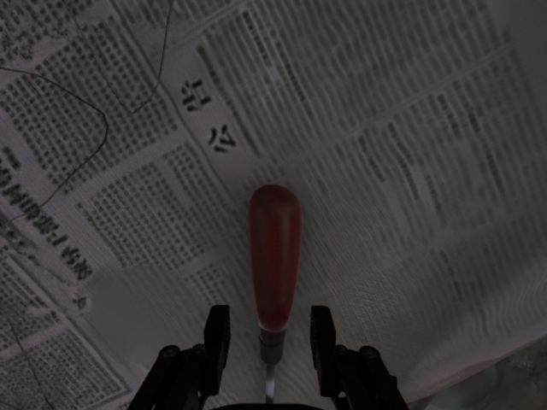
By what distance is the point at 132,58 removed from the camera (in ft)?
0.46

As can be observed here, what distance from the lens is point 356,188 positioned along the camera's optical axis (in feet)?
0.51

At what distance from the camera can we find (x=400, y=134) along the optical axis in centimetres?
14.7

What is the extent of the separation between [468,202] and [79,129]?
18.3 centimetres

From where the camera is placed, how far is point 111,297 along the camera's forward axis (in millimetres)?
178

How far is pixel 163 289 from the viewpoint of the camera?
17.5 cm

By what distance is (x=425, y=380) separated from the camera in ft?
0.58

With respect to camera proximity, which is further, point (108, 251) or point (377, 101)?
point (108, 251)

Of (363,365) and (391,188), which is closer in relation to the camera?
(363,365)

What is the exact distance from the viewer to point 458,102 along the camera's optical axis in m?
0.14

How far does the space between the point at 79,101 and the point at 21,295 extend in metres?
0.11

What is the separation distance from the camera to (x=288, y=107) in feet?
0.48

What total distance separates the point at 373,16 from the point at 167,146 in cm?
10.6

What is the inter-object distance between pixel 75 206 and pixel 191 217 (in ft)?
0.19

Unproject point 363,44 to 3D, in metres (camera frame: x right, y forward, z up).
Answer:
(0.039, 0.138, 0.069)

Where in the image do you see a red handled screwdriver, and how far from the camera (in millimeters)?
(277, 233), 136 millimeters

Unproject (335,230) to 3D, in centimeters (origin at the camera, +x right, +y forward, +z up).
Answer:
(3.1, 16.0, -1.3)

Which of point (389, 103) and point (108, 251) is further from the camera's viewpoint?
point (108, 251)
